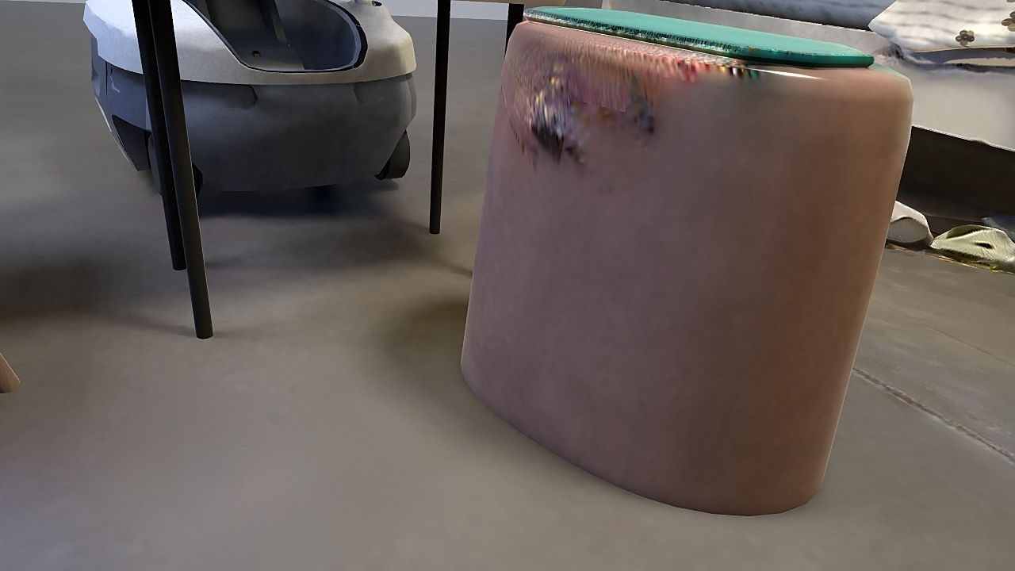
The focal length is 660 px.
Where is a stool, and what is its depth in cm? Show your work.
Position in the image: (624, 354)
Edge pixels: (649, 498), (712, 54)
Size in pixels = √((712 - 649)² + (498 - 54)²) = 448 px
Real size ≈ 44.4 cm
Distance = focal length · real size / size in pixels = 660 · 44.4 / 448 = 65.4 cm
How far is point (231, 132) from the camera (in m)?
1.171
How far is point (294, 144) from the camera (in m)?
1.226
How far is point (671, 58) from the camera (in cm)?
56.3
